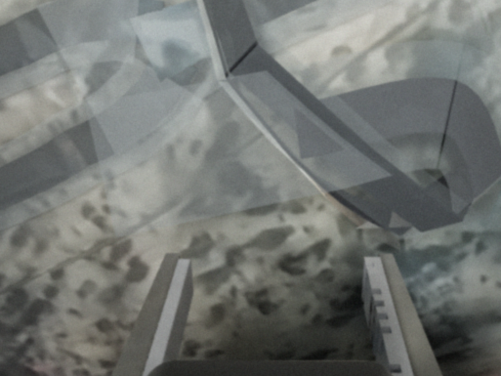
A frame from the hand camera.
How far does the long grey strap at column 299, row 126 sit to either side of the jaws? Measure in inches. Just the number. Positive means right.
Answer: 0.3
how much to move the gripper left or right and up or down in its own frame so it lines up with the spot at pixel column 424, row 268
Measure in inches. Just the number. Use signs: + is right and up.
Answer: [3.6, -4.8]
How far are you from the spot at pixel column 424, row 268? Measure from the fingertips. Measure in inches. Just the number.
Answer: 8.9
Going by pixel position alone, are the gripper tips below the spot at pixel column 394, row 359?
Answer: no
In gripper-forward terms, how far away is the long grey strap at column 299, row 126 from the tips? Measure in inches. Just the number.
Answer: 4.0
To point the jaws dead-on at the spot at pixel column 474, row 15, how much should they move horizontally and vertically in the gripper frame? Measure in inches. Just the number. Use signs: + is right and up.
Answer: [4.1, 1.4]
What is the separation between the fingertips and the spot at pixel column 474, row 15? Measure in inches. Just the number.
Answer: 8.2
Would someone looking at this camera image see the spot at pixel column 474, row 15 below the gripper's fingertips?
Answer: no
